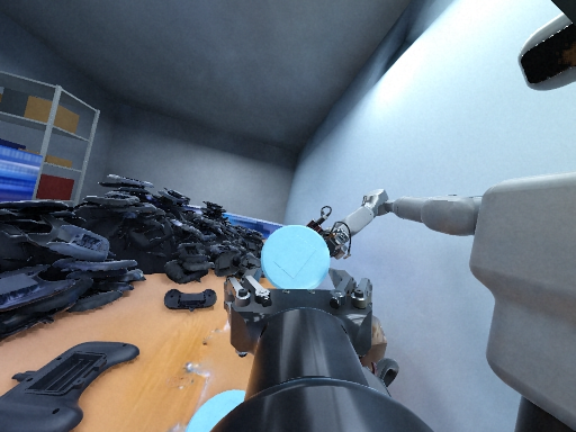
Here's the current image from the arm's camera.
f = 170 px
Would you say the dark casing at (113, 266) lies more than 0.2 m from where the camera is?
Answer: Yes.
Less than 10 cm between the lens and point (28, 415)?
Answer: No.
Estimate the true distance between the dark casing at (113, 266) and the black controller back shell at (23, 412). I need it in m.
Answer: 0.244 m.
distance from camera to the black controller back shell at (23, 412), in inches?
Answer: 6.9 in.
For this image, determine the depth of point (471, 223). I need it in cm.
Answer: 41.0 cm.
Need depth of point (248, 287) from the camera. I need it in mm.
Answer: 138 mm.
